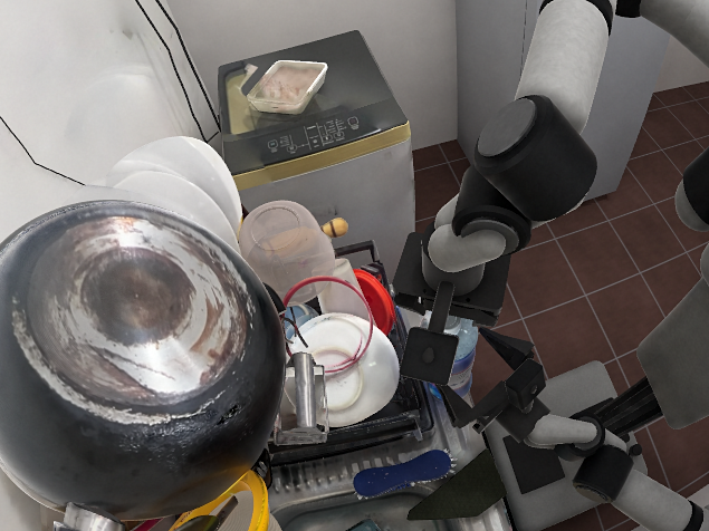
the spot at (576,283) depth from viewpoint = 171.0 centimetres
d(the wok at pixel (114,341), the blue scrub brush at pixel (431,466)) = 53.0 centimetres
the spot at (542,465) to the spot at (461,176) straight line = 138.6 centimetres
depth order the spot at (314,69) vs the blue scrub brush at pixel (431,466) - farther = the spot at (314,69)
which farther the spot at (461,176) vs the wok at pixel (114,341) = the spot at (461,176)
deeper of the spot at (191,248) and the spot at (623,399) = the spot at (623,399)
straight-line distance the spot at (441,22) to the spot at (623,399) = 155.7 centimetres
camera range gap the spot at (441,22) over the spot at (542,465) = 42.4 centimetres
